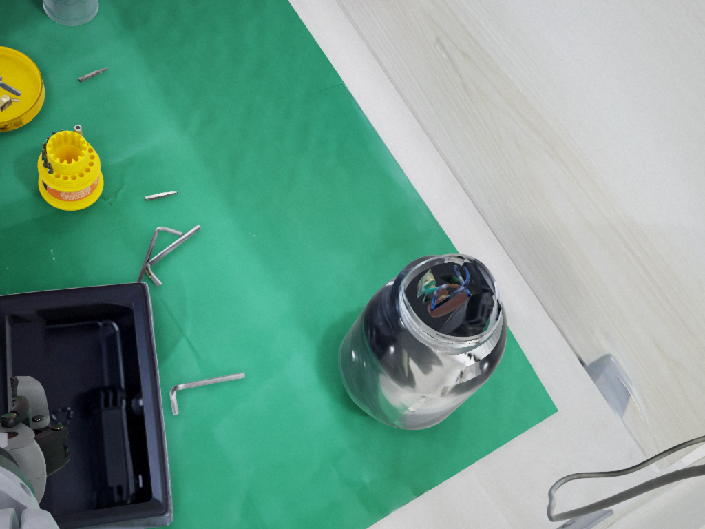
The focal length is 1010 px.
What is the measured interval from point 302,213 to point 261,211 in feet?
0.117

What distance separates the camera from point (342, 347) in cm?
79.9

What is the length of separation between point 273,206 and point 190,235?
0.077 meters

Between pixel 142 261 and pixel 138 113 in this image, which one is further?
pixel 138 113

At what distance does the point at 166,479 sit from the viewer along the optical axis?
716 millimetres

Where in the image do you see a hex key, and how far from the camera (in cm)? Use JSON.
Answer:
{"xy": [238, 375], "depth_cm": 79.1}

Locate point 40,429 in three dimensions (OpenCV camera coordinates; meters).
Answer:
(-0.190, 0.100, 0.614)

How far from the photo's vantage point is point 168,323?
0.801 m

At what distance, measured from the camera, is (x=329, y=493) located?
76.8 centimetres

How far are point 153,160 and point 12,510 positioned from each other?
475 mm

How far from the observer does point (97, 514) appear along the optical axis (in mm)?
697

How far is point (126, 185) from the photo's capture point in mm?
846

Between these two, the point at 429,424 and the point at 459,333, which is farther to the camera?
the point at 429,424

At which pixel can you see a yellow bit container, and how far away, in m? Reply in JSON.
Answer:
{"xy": [68, 179], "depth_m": 0.793}

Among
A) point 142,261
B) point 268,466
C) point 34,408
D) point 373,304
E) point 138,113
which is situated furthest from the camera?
point 138,113

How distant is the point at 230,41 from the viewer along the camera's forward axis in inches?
36.54

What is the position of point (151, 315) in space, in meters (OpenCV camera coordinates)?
(-0.153, 0.039, 0.766)

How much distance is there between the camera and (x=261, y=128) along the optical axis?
895 mm

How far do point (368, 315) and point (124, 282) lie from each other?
21.5 cm
